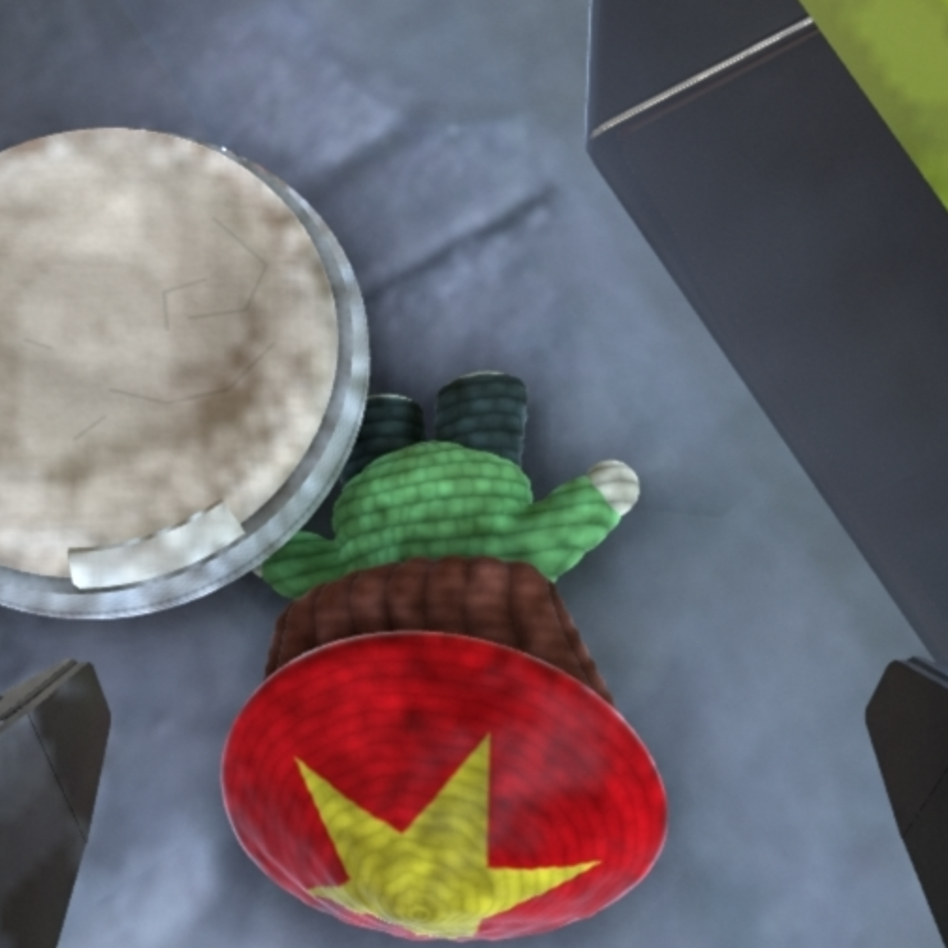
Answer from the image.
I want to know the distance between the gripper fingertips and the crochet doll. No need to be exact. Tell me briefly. Estimated at 6 centimeters.
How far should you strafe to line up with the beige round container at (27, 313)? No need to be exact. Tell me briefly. Something like 8 centimeters left.
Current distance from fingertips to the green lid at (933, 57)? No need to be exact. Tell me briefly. It measures 8 centimeters.
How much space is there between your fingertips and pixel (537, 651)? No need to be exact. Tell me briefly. The gap is 6 centimeters.
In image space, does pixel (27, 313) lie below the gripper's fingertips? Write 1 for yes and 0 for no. 0.
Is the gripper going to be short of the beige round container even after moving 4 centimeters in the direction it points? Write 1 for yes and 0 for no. 1
